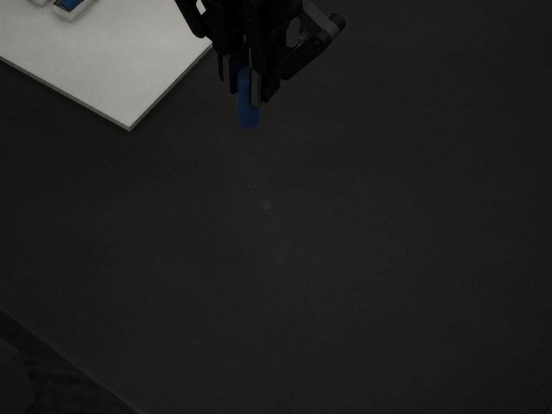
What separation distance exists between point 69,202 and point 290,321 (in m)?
0.193

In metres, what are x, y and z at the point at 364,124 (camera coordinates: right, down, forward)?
(0.071, -0.066, 0.834)

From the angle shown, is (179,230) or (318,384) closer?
(318,384)

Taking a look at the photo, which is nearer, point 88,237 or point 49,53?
point 88,237

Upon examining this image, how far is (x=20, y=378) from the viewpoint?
1412mm

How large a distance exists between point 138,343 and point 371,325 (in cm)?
16.2

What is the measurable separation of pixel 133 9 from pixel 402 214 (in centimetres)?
30.1

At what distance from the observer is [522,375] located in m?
0.708

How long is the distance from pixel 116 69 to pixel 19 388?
0.714 m

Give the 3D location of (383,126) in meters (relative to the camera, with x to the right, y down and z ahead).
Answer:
(0.086, -0.065, 0.833)

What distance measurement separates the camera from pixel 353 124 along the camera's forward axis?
2.735ft

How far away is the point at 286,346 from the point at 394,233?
12.5 centimetres

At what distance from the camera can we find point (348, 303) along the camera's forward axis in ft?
2.419

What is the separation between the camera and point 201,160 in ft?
2.649

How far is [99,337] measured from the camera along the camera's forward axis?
0.716 meters

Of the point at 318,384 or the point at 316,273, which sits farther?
the point at 316,273

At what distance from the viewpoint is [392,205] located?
788mm

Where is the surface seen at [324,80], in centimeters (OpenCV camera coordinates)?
(4.0, -10.5, 86.0)

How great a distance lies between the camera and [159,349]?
2.336 feet

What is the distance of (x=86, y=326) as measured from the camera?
0.720m

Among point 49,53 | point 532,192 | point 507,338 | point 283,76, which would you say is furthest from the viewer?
point 49,53

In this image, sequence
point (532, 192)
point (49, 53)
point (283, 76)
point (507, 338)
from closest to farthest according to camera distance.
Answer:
point (283, 76) < point (507, 338) < point (532, 192) < point (49, 53)

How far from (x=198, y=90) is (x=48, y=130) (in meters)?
0.125
